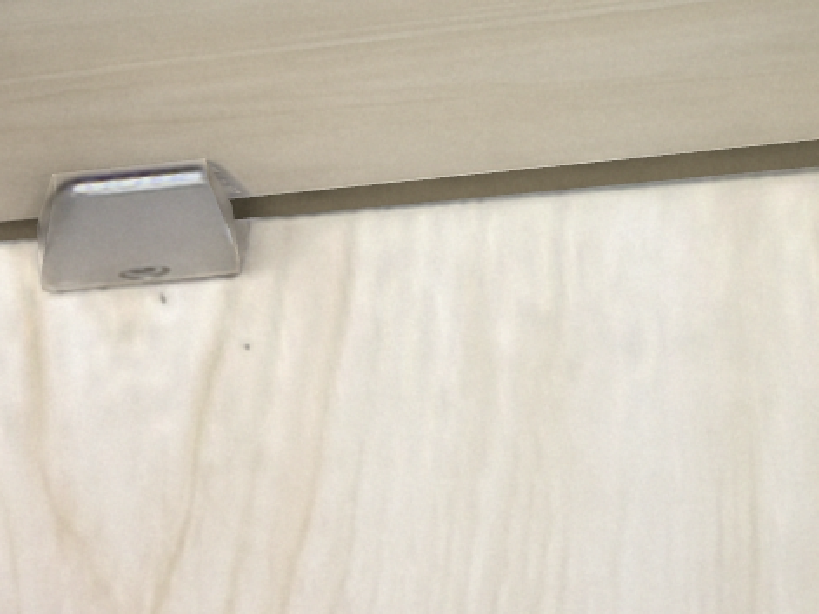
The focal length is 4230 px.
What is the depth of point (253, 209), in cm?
98.5
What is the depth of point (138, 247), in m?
0.959
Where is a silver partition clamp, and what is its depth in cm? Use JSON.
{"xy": [80, 235], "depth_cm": 95.0}
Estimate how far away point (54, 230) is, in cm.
94.6
